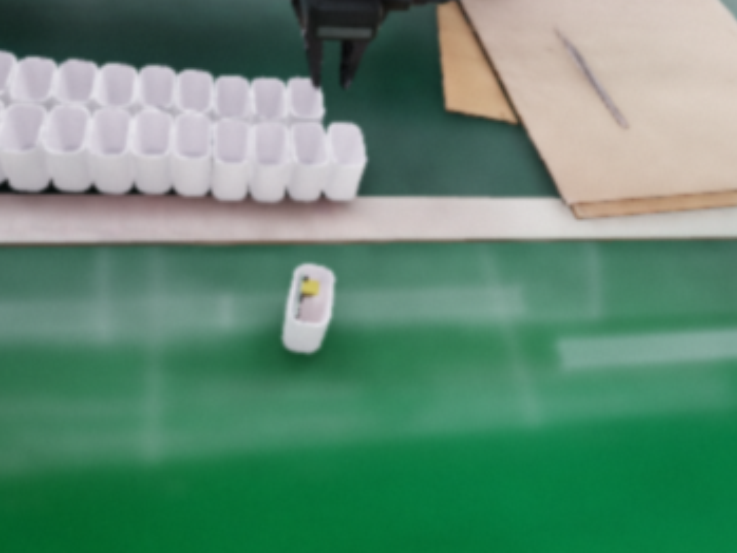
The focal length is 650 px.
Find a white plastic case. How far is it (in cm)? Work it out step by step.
Location: (341, 174)
Opposite edges: (343, 200), (346, 124)
Span in the image = sqrt((346 - 343)**2 + (200 - 124)**2) = 76 px
True span ~ 6.0 cm
Distance from the camera = focal length * true span / span in the image = 650 * 6.0 / 76 = 51.3 cm
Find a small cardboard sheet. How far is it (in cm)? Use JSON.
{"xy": [457, 51], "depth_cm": 65.3}
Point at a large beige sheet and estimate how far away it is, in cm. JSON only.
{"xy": [621, 15], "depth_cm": 75.5}
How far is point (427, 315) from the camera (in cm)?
48.0
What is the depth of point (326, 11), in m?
0.345
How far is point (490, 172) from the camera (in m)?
0.573
